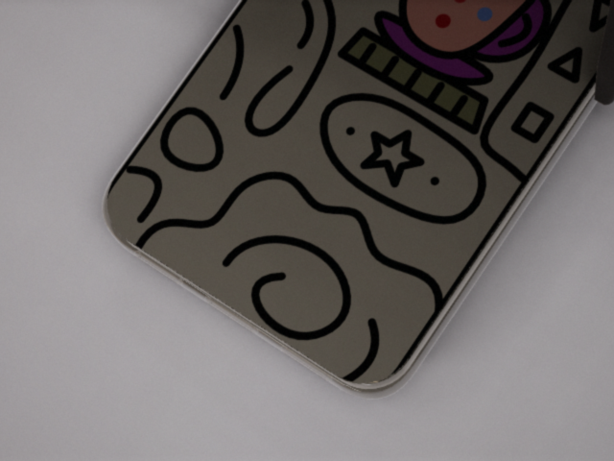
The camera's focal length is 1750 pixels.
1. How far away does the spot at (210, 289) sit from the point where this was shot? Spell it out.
Thirty-eight centimetres
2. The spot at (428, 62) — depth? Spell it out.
Thirty-eight centimetres
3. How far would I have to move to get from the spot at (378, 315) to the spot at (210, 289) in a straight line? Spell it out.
Four centimetres
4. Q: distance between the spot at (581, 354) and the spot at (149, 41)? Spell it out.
Thirteen centimetres
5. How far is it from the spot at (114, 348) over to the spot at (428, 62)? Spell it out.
Nine centimetres
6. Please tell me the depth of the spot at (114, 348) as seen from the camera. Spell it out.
Thirty-nine centimetres
